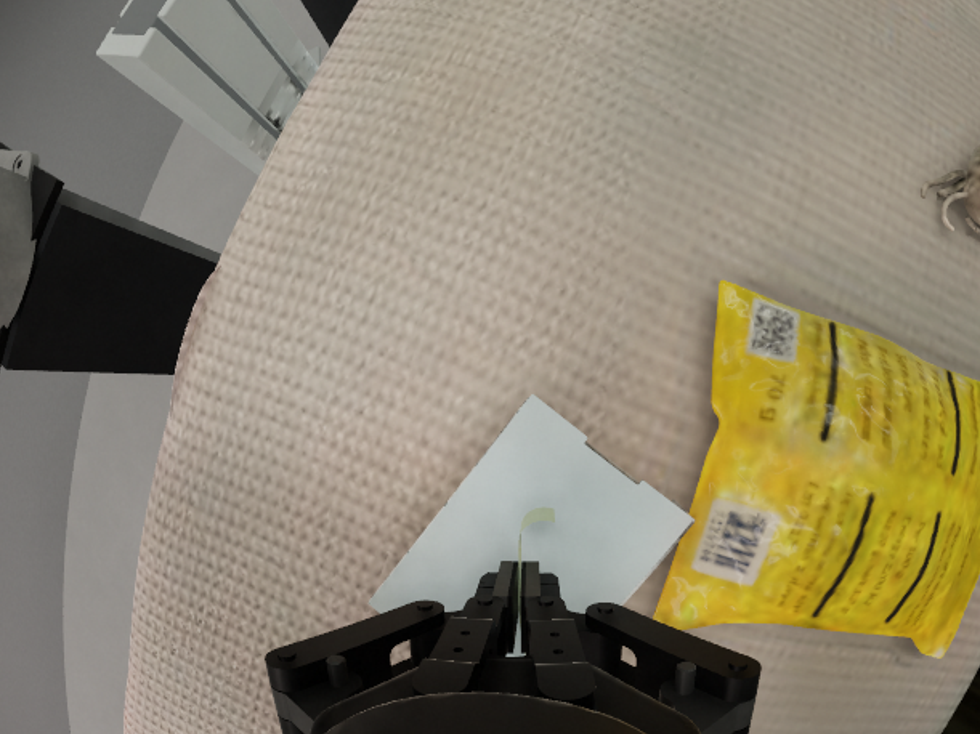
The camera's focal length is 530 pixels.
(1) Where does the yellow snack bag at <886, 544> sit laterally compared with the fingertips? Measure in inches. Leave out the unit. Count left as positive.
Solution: -6.9
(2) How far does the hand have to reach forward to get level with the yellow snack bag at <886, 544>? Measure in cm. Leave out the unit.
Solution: 1.9
